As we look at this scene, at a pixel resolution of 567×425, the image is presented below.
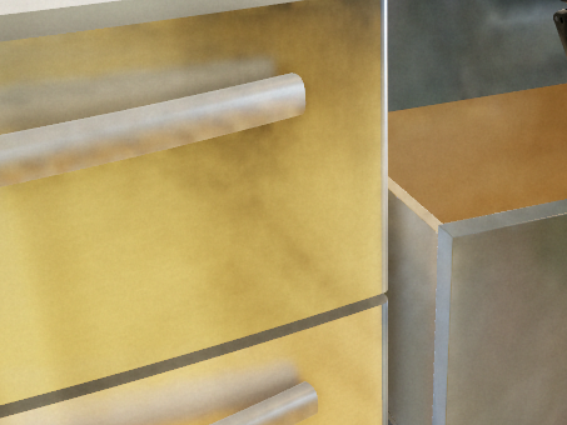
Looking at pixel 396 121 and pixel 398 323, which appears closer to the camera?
pixel 398 323

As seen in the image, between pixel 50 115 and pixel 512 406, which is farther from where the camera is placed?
pixel 512 406

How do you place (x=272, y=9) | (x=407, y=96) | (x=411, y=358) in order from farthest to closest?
(x=407, y=96) → (x=411, y=358) → (x=272, y=9)

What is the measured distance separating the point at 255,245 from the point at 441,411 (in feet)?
0.726

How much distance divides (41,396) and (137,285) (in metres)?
0.103

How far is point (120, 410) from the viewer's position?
55.4cm

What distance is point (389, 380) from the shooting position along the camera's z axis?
804 millimetres

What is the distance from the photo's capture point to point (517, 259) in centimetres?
59.2

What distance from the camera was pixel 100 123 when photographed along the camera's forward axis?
43.0 cm

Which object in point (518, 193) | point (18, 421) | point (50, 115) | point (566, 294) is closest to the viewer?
point (50, 115)

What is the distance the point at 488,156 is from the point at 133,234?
78.0cm

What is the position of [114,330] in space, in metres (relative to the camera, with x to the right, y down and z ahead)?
(-0.111, 0.078, 0.529)

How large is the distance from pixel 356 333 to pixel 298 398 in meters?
0.070

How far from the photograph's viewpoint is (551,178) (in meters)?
1.223

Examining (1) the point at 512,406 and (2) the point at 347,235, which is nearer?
(2) the point at 347,235

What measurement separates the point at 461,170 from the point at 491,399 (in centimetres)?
57.4

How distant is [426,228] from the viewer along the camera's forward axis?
0.653 meters

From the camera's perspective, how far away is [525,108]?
3.799 ft

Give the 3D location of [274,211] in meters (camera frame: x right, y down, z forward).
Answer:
(-0.006, 0.000, 0.545)

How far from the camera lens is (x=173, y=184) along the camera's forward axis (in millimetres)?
506

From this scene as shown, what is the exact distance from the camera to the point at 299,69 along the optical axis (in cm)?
51.3

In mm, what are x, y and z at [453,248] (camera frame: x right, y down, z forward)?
(121, 25, 570)

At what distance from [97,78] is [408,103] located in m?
0.428
